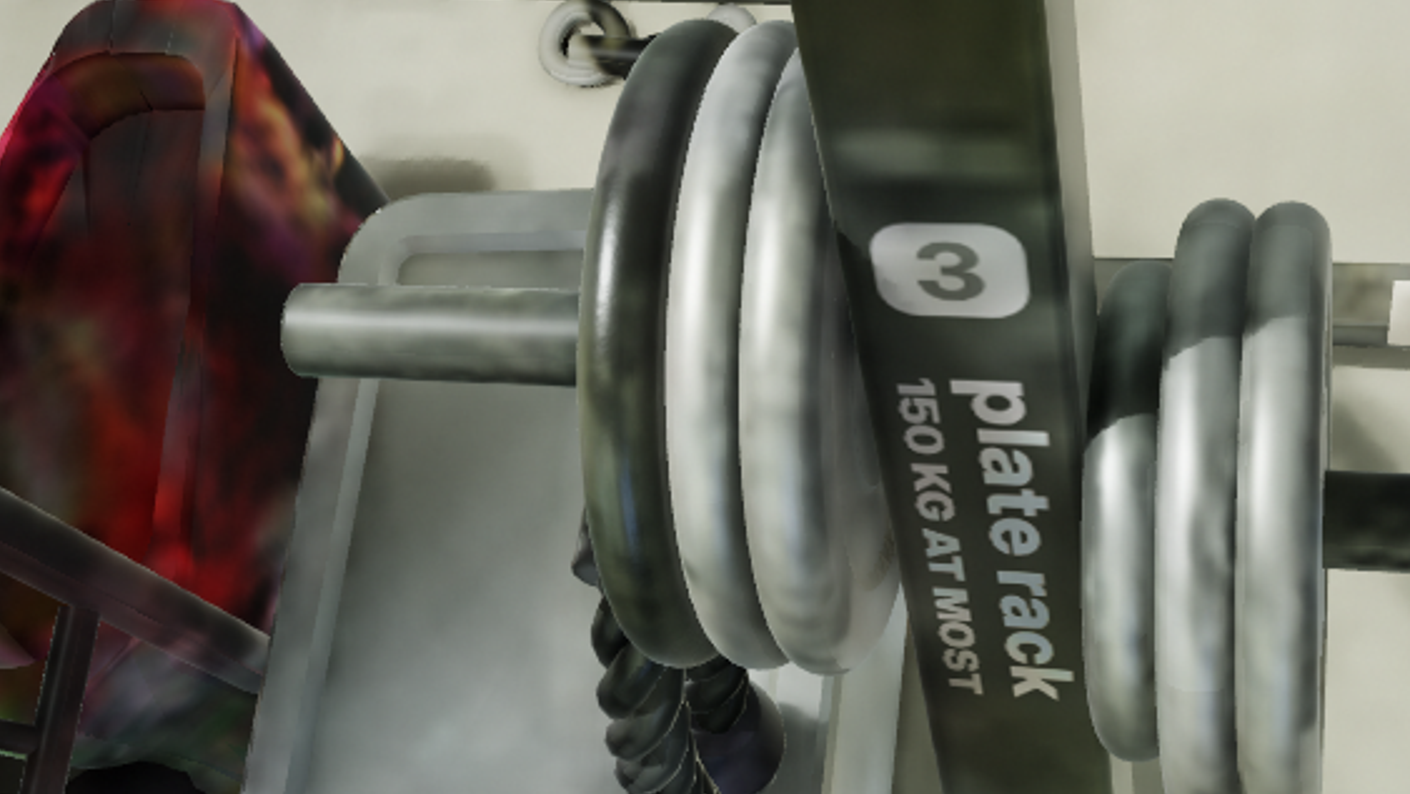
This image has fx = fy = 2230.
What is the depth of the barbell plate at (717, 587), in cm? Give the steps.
Actual size ≈ 14.5 cm
Opposite edges: (724, 655), (734, 40)
Size in pixels = √((734 − 724)² + (655 − 40)²) = 615 px
Distance = focal length × actual size ÷ size in pixels = 2230 × 14.5 ÷ 615 = 52.6 cm
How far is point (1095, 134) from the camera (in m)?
1.441
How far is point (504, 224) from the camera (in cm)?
109.6
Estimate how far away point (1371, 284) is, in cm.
127.3
